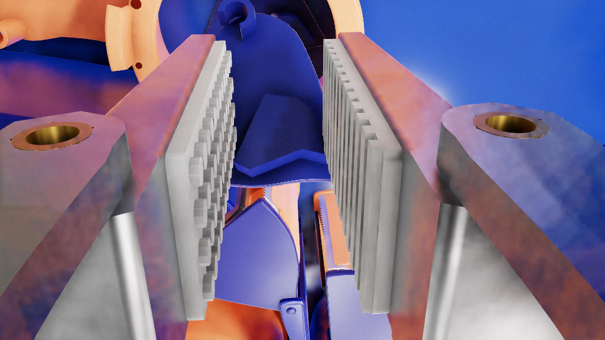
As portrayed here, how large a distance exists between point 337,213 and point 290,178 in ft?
0.362

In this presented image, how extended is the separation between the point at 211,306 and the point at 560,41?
194 millimetres

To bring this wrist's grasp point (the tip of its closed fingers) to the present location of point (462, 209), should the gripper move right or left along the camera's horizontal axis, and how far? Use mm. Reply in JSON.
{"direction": "right", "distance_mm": 17}

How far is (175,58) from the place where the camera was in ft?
0.269

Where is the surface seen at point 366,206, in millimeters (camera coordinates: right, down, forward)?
(7, 4, 57)

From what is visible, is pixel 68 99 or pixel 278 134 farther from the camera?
pixel 68 99

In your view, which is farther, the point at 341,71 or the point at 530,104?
the point at 530,104

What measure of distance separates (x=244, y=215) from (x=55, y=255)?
0.144 m

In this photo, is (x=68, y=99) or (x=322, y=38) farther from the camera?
(x=322, y=38)

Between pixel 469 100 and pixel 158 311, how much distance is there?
203mm

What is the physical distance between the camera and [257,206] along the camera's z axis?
172mm

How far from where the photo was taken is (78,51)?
207 mm

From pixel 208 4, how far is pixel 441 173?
17.7 cm

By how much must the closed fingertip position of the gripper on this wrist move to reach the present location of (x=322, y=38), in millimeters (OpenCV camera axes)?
(13, -38, 105)

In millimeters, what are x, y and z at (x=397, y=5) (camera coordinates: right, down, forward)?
(38, -66, 205)

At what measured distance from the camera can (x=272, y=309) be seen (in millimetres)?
191

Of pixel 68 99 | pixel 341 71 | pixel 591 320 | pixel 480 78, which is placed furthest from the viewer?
pixel 480 78

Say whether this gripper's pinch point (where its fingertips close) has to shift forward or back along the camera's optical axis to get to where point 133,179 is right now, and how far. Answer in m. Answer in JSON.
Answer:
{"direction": "back", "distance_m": 0.057}

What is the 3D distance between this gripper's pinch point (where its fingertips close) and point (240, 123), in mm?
17

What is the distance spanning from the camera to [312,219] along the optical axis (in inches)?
9.73

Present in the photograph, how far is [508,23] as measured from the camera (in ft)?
0.692

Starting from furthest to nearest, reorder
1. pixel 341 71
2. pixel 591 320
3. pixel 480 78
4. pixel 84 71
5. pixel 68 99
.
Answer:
pixel 480 78 > pixel 84 71 > pixel 68 99 > pixel 341 71 > pixel 591 320

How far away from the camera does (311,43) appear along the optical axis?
198 millimetres

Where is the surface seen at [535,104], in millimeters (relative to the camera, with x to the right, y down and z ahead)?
(103, -29, 227)

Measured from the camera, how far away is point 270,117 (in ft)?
0.348

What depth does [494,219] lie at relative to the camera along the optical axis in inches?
1.33

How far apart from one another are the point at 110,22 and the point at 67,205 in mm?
132
